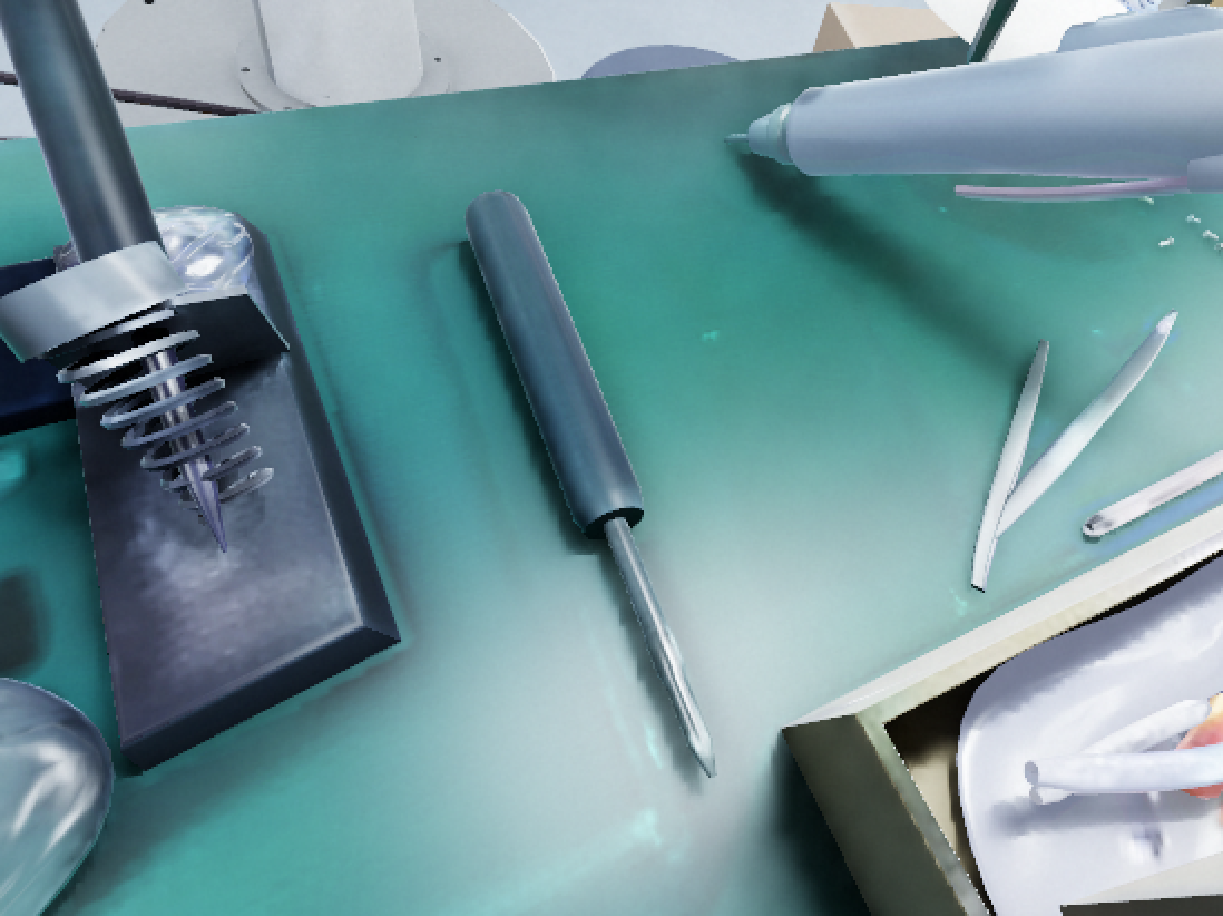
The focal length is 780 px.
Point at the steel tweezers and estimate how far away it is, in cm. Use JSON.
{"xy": [981, 562], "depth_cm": 25.5}
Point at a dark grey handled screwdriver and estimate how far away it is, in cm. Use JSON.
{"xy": [582, 455], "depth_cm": 22.5}
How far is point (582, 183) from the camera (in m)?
0.32
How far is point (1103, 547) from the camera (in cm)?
27.2
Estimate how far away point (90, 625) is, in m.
0.20
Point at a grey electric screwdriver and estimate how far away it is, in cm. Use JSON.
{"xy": [1150, 99], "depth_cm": 21.1}
